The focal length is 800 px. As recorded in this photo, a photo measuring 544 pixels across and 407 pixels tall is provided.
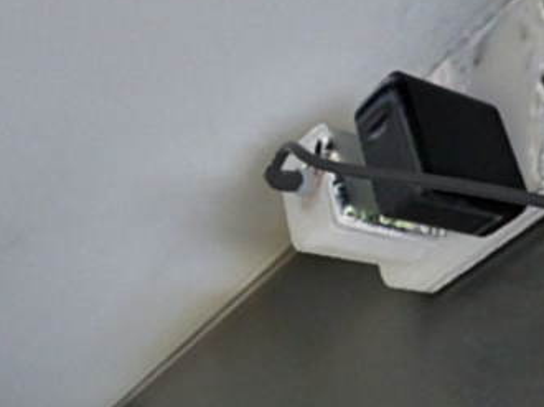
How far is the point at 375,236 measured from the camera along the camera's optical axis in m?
0.302

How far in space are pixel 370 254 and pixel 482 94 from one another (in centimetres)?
7.6

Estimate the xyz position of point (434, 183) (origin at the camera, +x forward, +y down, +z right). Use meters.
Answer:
(0.232, -0.006, 0.047)

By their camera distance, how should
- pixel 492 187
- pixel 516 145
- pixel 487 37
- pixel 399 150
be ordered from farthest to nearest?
pixel 487 37, pixel 516 145, pixel 399 150, pixel 492 187

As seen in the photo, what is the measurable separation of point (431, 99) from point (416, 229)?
0.178 feet

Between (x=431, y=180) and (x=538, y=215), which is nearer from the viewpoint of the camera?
(x=431, y=180)

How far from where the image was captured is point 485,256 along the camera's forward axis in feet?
1.087

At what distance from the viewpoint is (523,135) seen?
29.4 centimetres

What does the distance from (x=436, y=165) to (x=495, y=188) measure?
3.4 centimetres

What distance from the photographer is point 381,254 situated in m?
0.317

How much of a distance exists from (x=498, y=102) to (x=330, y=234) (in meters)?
0.083

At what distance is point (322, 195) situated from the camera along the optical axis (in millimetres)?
297

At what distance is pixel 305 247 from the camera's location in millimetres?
302

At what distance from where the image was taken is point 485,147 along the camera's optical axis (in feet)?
0.930

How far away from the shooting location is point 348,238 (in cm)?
30.0

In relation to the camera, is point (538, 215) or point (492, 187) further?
point (538, 215)

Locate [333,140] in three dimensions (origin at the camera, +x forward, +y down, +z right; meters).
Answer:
(0.302, -0.023, 0.024)
